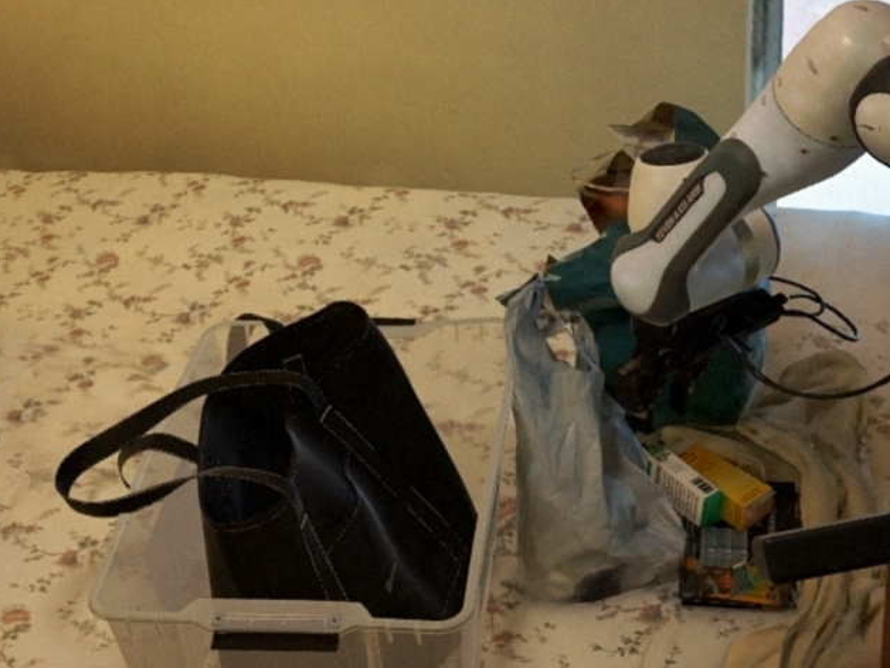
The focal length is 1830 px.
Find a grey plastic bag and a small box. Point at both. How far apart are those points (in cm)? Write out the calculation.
Grey plastic bag: at (576, 495), depth ~ 202.1 cm
Small box: at (703, 511), depth ~ 209.8 cm
Gap in the image plane ~ 16.5 cm
Depth gap = 209.8 - 202.1 = 7.7 cm
Distance = sqrt(gap in the image plane**2 + depth gap**2) = sqrt(16.5**2 + 7.7**2) = 18.2 cm
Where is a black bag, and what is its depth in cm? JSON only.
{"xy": [363, 488], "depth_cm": 202.9}
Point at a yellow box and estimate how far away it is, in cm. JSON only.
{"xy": [748, 491], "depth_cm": 209.9}
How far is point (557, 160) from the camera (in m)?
3.110
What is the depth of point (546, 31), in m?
2.991
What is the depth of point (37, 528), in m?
2.350
